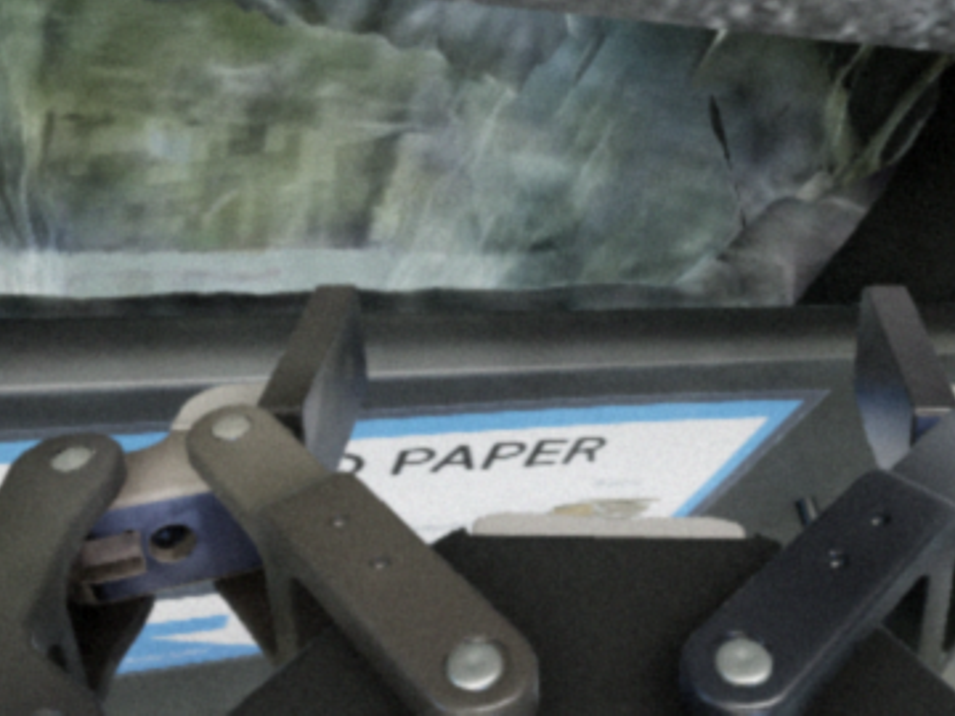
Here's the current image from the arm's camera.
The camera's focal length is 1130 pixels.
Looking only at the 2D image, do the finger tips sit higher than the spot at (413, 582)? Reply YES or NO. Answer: YES
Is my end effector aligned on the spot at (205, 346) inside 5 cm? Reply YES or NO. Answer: NO
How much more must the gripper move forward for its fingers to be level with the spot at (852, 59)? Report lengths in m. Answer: 0.266 m
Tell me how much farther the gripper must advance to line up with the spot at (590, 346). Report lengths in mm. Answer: 87 mm
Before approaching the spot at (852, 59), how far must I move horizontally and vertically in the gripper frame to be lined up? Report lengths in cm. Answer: 10.0 cm to the right / 4.1 cm down
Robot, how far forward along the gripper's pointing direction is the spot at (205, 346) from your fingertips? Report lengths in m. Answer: 0.053 m
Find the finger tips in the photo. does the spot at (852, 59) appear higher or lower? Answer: higher
